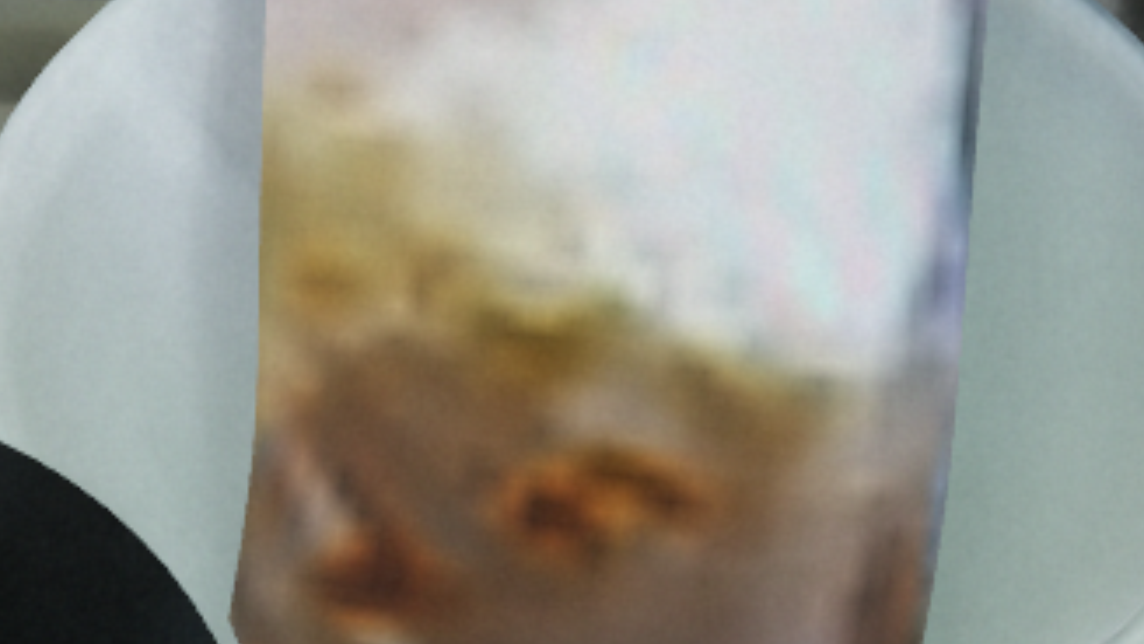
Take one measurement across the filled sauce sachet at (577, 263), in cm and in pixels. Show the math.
Physical size ≈ 6.6 cm
Endpoints: (259, 246), (965, 285)
Size in the image = √((965 - 259)² + (285 - 246)²) = 707 px
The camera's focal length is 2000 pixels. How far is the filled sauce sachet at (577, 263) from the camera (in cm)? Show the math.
Distance from the camera = focal length × physical size / size in the image = 2000 × 6.6 / 707 = 18.7 cm
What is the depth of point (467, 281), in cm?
18.8
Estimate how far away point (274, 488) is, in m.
0.193
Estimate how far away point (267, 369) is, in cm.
19.2
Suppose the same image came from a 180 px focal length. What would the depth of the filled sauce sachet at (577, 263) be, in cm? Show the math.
Distance from the camera = focal length × physical size / size in the image = 180 × 6.6 / 707 = 1.7 cm
